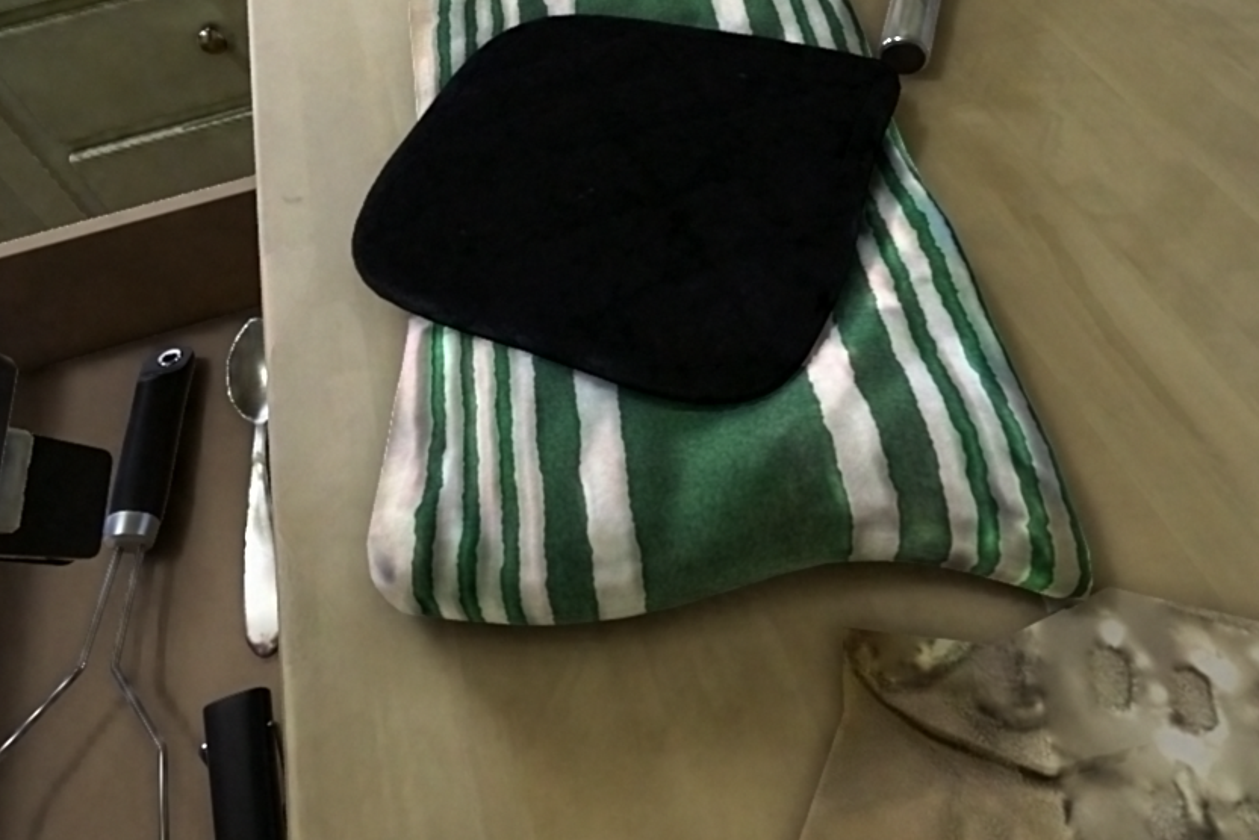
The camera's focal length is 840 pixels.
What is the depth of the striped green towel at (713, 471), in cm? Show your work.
Physical size ~ 16.9 cm
Opposite edges: (391, 603), (1007, 351)
Apparent size = sqrt((1007 - 391)**2 + (603 - 351)**2) = 666 px
Distance from the camera = focal length * physical size / apparent size = 840 * 16.9 / 666 = 21.3 cm
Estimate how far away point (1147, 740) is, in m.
0.188
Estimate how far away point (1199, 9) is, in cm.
34.1
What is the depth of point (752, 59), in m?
0.310
